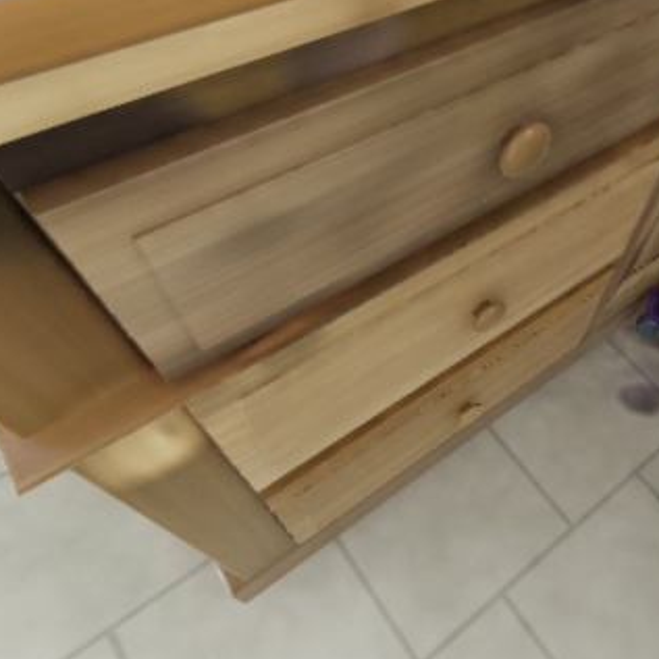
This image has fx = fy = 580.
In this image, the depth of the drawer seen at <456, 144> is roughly 35.6cm.
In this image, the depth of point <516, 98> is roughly 35.1cm.
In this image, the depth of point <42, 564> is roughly 100.0cm.
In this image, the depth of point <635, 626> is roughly 79.5cm.
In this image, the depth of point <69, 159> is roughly 27.9cm.
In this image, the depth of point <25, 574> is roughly 99.7cm.
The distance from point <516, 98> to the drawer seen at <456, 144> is 5.0cm.
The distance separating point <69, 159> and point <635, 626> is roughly 92.6cm.
